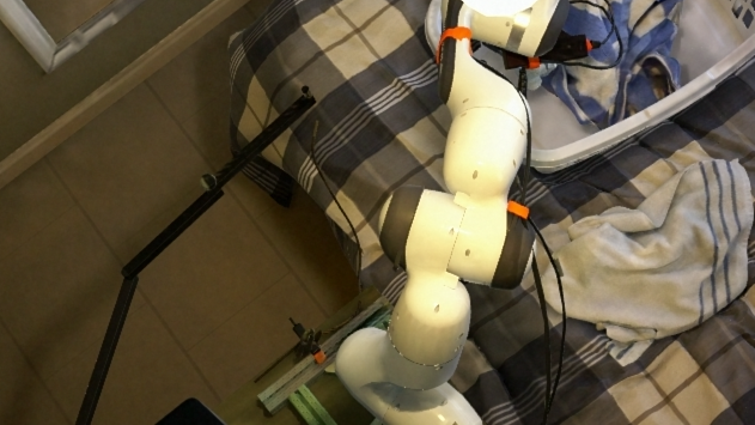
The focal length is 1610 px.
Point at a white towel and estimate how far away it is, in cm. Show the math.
Pixel: (657, 265)
Edges: (637, 206), (697, 325)
Apparent span = √((697 − 637)² + (325 − 206)²) = 133 px
True span ≈ 23.4 cm
Depth = focal length × true span / apparent span = 1610 × 23.4 / 133 = 283.3 cm
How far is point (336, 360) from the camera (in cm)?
243.6
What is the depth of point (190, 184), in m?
3.810
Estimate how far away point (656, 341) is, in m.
2.786
